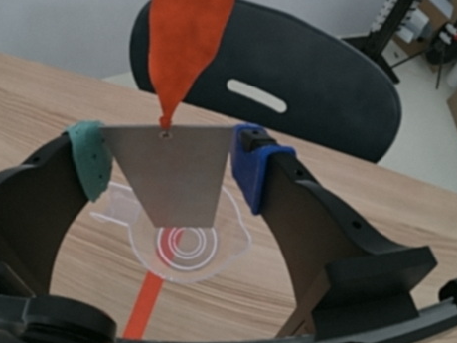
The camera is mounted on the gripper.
* **the orange tape at (x=146, y=301) depth along approach from the fingertips:** 3 cm
* **the orange tape at (x=146, y=301) left-right relation to gripper:** Left
